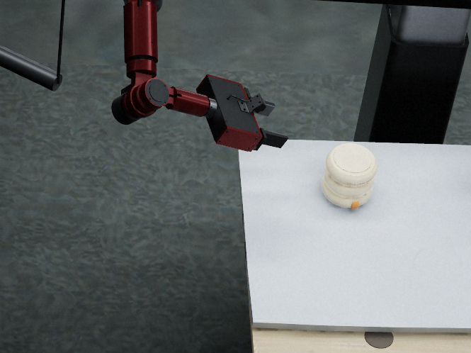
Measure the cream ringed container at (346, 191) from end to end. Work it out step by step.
True span ≈ 12.9 cm
Edges: (343, 206), (355, 143)
Span in the image = sqrt((355 - 343)^2 + (206 - 143)^2) = 64 px
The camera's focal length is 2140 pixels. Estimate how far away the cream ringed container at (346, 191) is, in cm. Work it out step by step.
Distance = focal length * true span / span in the image = 2140 * 12.9 / 64 = 431.3 cm
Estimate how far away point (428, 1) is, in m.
2.61
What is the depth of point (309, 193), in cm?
433.3
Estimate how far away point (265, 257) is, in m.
4.20
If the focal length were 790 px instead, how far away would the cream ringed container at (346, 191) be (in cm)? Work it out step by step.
Distance = focal length * true span / span in the image = 790 * 12.9 / 64 = 159.2 cm
